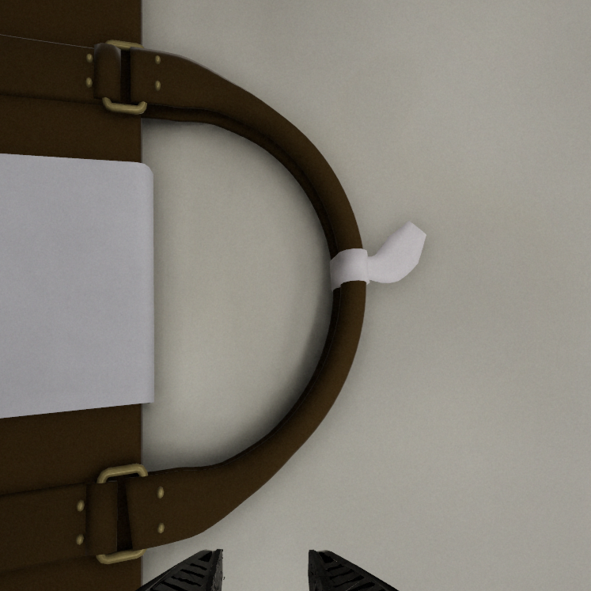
[INFO] distance from the surface at x=367, y=400 to the surface at x=378, y=278 (centimetres): 6.4
[INFO] distance camera to the surface at x=512, y=55 (centimetres): 31.5
[INFO] camera range to the surface at x=367, y=400 (centimetres): 22.9
[INFO] the surface at x=401, y=281 depth estimate (centimetres): 25.2
[INFO] the surface at x=526, y=569 depth (centimetres): 22.9
[INFO] the surface at x=179, y=312 range from camera (centimetres): 21.5
[INFO] estimated 3D distance, the surface at x=401, y=281 to the surface at x=358, y=562 (centimetres): 14.9
